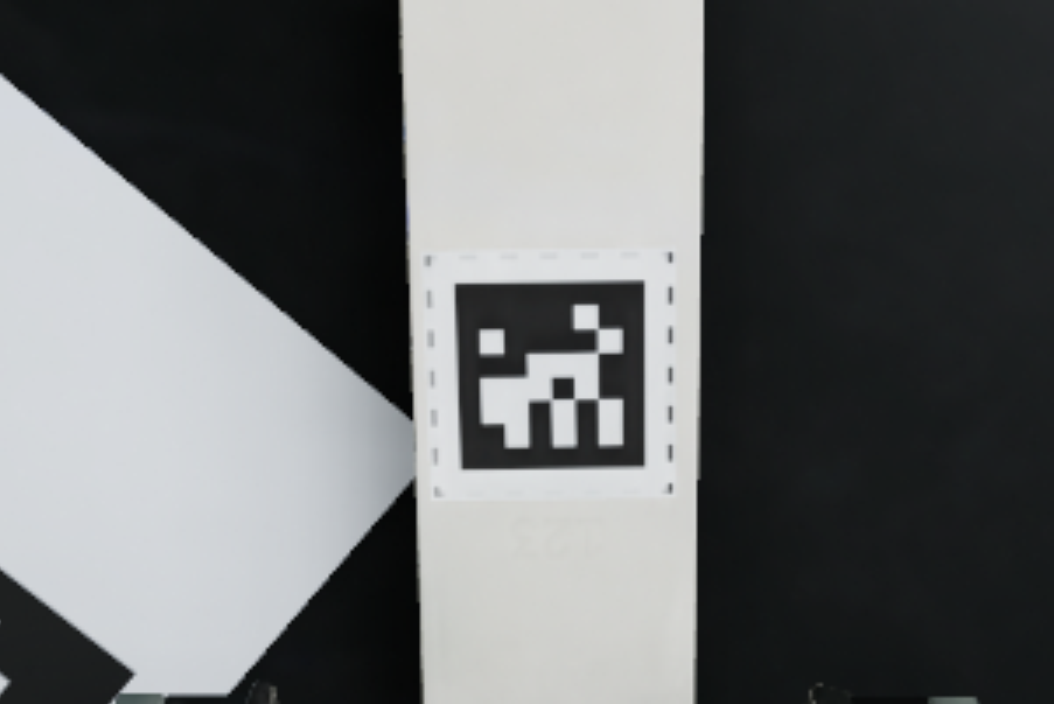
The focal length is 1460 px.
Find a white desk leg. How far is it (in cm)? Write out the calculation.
Pixel: (583, 183)
Opposite edges: (414, 352), (700, 352)
Span in the image = 700 − 414 = 286 px
Physical span ≈ 3.0 cm
Depth = focal length × physical span ÷ span in the image = 1460 × 3.0 ÷ 286 = 15.3 cm
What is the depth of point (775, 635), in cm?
19.1
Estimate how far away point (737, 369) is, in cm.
18.3
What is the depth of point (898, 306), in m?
0.181
